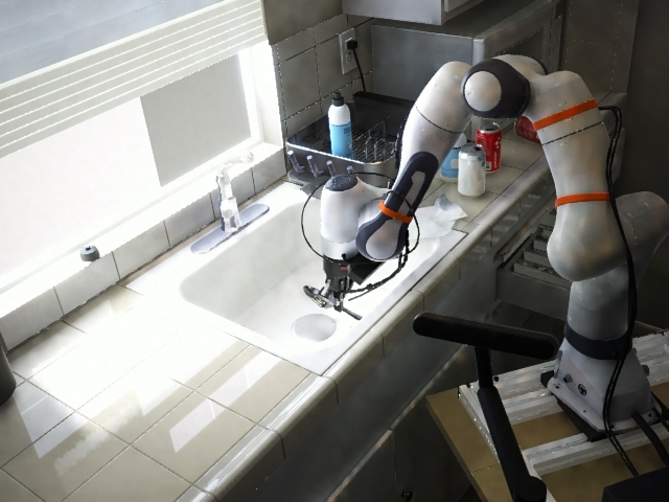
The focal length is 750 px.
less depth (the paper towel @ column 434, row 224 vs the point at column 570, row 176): the point at column 570, row 176
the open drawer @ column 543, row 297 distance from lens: 1.81 m
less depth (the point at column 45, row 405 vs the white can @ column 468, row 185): the point at column 45, row 405
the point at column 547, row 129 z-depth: 1.29 m
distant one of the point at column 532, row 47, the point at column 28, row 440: the point at column 532, row 47
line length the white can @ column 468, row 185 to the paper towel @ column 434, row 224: 0.16 m
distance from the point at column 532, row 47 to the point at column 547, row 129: 0.96 m
